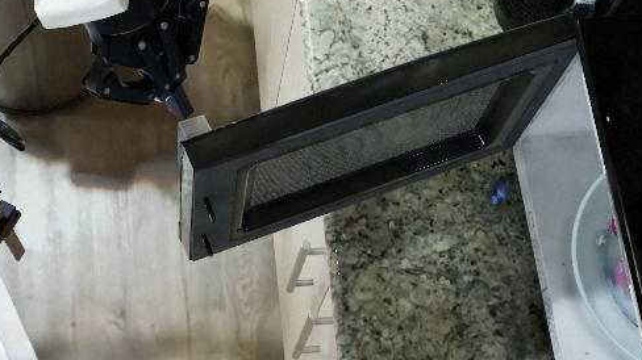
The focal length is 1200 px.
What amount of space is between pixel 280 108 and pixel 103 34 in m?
0.175

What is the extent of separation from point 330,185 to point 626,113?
32.4cm

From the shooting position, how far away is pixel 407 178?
1273mm

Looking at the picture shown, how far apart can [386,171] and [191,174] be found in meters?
0.296

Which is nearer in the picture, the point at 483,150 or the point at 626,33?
the point at 626,33

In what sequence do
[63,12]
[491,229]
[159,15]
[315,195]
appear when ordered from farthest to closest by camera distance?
1. [491,229]
2. [315,195]
3. [159,15]
4. [63,12]

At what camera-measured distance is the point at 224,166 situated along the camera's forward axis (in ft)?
3.333

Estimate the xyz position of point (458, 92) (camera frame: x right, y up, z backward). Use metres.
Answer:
(0.125, 0.079, -1.085)

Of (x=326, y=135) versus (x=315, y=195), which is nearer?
(x=326, y=135)

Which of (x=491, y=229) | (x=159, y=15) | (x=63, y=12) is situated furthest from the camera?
(x=491, y=229)

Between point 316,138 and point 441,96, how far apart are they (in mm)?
122

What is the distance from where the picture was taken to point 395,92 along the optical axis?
1.047 metres

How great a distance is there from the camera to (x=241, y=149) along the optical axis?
1013 millimetres

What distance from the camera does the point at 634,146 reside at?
1.053 meters

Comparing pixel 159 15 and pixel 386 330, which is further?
pixel 386 330

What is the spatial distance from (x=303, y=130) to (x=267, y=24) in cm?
100.0

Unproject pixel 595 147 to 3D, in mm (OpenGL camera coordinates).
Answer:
(301, 35, -1311)

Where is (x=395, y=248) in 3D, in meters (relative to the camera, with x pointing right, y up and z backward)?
(0.081, -0.075, -1.302)

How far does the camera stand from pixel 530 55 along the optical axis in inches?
42.42

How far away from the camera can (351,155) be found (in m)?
1.184

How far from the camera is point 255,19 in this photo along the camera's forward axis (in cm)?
219.1

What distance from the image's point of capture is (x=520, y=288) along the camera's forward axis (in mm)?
1303

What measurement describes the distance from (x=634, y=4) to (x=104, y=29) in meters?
0.613
